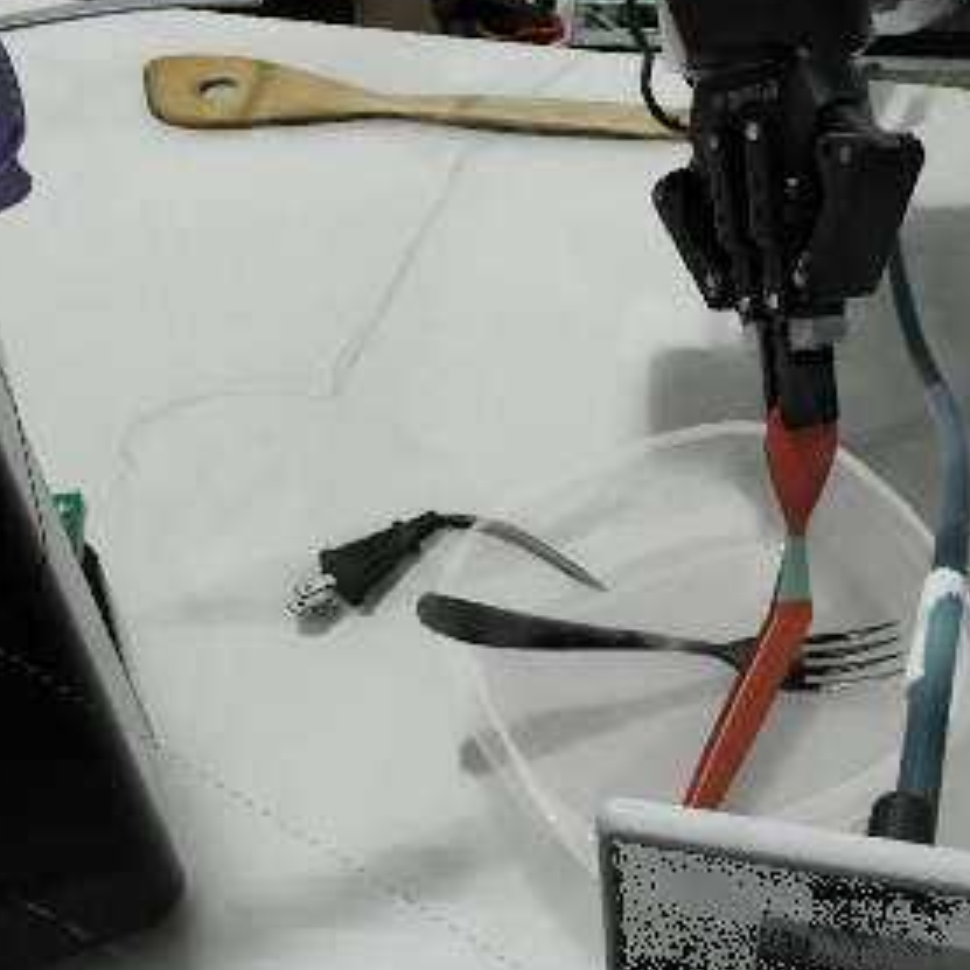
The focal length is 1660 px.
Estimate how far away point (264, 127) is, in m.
0.839
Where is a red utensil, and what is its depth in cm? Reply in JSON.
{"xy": [817, 449], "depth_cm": 57.8}
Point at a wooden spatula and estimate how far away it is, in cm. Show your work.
Location: (187, 103)
Edges: (143, 89), (623, 103)
Span in pixels = sqrt((623 - 143)^2 + (103 - 89)^2) = 480 px
True span: about 24.8 cm
Depth = focal length * true span / span in pixels = 1660 * 24.8 / 480 = 85.8 cm
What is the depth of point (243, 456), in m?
0.678
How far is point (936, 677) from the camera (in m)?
0.326
